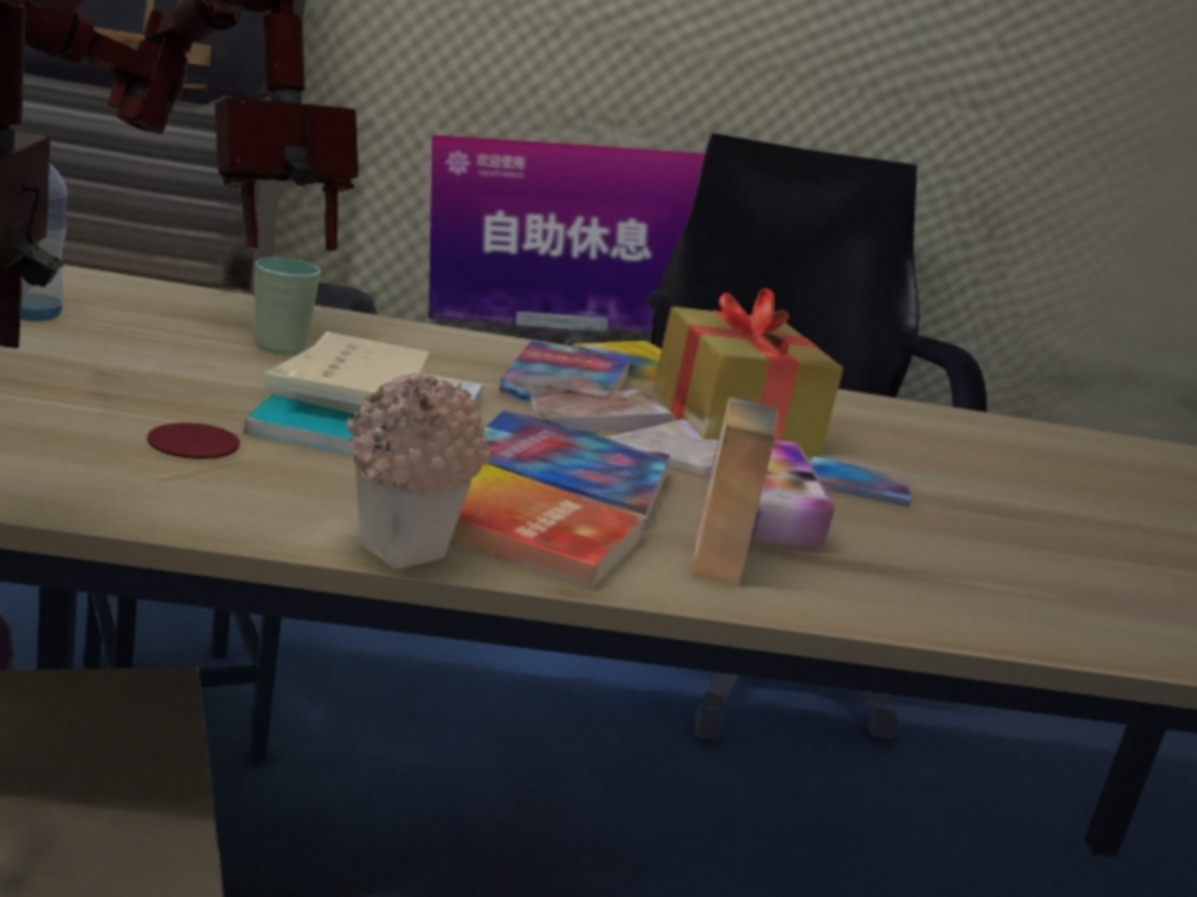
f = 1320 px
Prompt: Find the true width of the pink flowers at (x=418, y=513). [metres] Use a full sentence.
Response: The pink flowers at (x=418, y=513) have a width of 0.12 m.

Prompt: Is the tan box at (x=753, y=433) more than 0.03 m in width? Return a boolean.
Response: True

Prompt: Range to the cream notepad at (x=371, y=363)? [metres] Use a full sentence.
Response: The scene depth at the cream notepad at (x=371, y=363) is 1.47 m.

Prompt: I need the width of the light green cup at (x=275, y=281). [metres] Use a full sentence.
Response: The physical width of the light green cup at (x=275, y=281) comes out to 0.07 m.

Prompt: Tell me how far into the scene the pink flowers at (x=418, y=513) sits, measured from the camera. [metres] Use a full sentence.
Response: Along the camera's viewing axis, the pink flowers at (x=418, y=513) are 1.12 m out.

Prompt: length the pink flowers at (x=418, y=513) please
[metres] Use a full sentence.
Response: Along its longest axis, the pink flowers at (x=418, y=513) measure 0.17 m.

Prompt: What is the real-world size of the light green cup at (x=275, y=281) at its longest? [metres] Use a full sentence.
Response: The object referred to as the light green cup at (x=275, y=281) is roughly 0.12 m long.

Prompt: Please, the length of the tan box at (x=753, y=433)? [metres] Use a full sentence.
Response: In the real world, the longest dimension of the tan box at (x=753, y=433) is about 0.17 m.

